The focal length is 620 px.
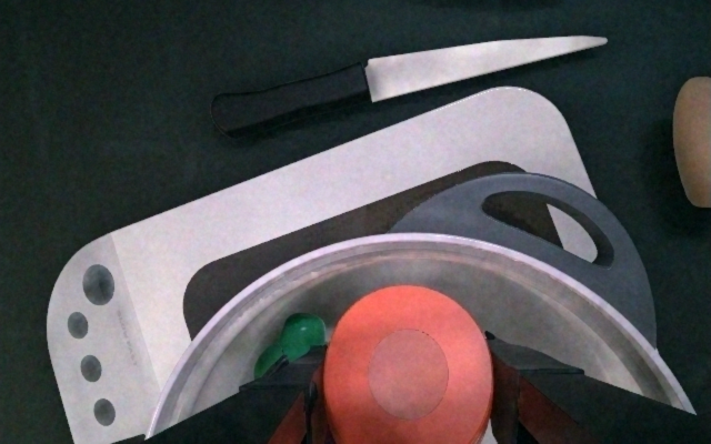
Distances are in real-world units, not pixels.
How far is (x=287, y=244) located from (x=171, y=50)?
96 mm

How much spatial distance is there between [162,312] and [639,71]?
176 millimetres

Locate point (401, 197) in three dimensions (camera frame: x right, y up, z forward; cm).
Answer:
(1.4, 0.7, 18.5)

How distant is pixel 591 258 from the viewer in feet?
0.58

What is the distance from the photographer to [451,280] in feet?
0.58

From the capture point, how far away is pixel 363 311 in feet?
0.44

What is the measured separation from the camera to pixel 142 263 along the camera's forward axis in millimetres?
194

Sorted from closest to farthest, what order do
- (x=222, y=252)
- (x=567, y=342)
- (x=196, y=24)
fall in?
(x=567, y=342) < (x=222, y=252) < (x=196, y=24)

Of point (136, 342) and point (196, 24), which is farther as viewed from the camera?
point (196, 24)

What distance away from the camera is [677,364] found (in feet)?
0.67

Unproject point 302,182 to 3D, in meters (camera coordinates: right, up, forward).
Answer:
(-0.016, 0.012, 0.189)

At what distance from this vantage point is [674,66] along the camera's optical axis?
21.0 centimetres

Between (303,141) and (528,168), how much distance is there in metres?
0.08

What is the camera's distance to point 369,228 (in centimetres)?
18.6

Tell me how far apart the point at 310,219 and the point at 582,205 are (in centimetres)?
8.5

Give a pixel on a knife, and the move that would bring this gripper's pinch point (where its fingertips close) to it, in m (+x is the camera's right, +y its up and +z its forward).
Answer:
(396, 79), offset (0.003, 0.080, 0.068)

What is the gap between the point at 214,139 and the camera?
8.98 inches

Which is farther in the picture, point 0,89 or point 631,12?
point 0,89
